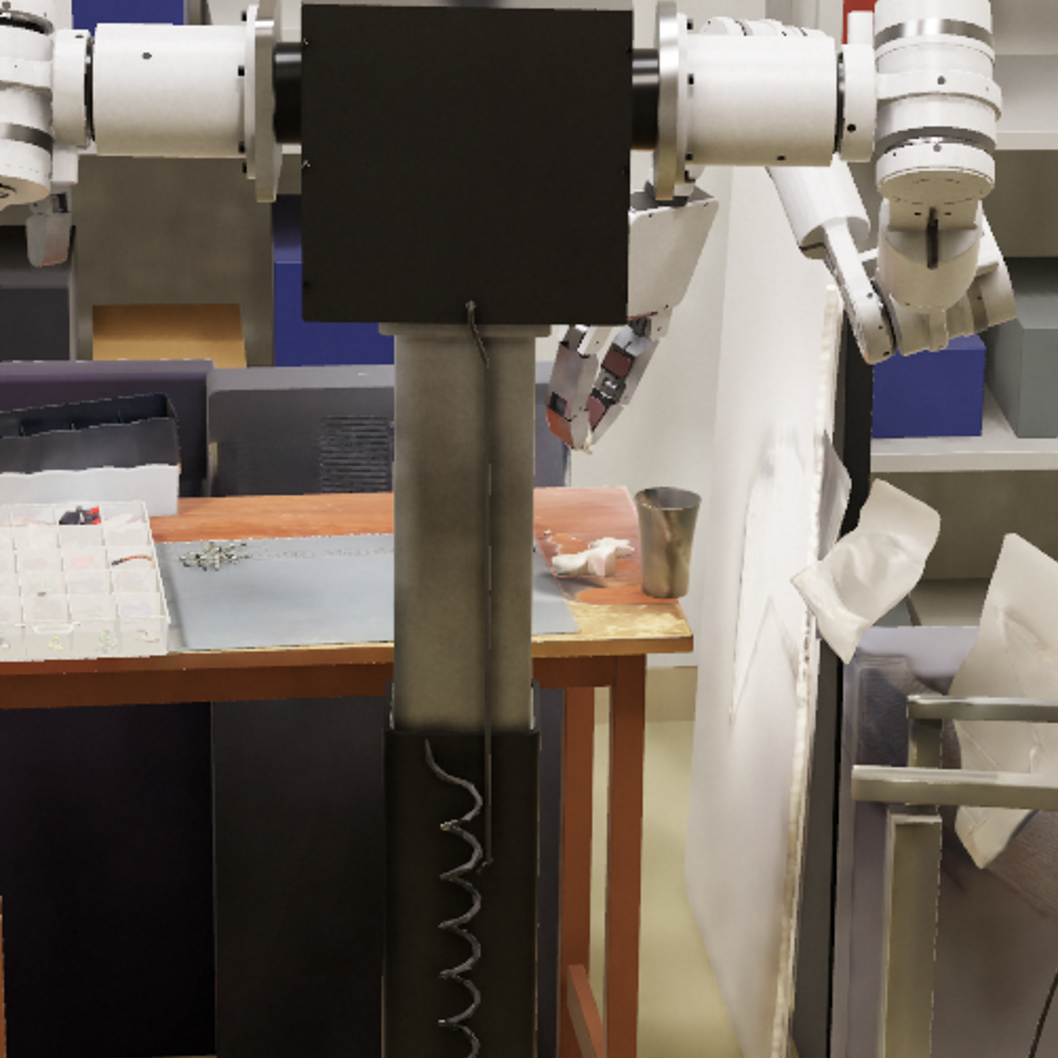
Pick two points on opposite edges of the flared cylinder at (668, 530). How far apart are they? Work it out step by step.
Real size ≈ 11.4 cm
Edges: (668, 487), (668, 598)
Apparent size = 598 - 487 = 111 px
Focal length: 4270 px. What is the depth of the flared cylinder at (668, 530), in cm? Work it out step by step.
Depth = focal length * real size / apparent size = 4270 * 11.4 / 111 = 438.5 cm
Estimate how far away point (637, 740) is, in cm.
429.1
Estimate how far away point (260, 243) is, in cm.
562.4
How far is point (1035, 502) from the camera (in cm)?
592.1
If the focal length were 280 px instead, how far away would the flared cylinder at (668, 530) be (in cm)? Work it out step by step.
Depth = focal length * real size / apparent size = 280 * 11.4 / 111 = 28.8 cm
